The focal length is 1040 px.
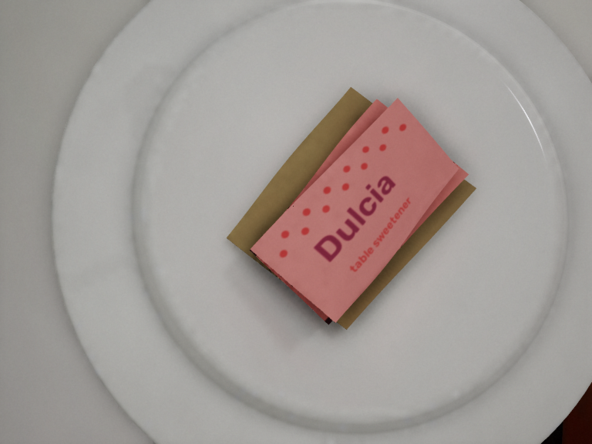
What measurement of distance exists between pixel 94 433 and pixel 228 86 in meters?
0.113

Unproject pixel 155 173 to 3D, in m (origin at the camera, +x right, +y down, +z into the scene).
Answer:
(-0.043, -0.015, 0.316)

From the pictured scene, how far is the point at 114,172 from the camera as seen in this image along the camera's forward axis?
32.3cm

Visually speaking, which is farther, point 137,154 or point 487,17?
point 487,17

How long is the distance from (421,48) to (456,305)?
3.26 inches

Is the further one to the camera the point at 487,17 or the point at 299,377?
the point at 487,17

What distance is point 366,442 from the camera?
1.043 feet

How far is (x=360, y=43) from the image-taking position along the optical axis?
1.086 ft

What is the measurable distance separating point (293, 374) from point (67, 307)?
0.236ft

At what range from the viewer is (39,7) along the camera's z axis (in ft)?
1.099

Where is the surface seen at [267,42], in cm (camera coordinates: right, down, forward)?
(-0.9, -5.6, 32.7)

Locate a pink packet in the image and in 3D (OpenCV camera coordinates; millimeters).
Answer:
[397,174], at (30, -14, 309)

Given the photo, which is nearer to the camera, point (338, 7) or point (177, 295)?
point (177, 295)

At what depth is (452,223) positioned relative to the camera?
0.325m

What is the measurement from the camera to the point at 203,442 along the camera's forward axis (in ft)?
1.032

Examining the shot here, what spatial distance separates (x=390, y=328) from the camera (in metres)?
0.317

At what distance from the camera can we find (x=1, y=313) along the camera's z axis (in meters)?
0.317

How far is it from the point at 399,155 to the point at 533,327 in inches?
2.74
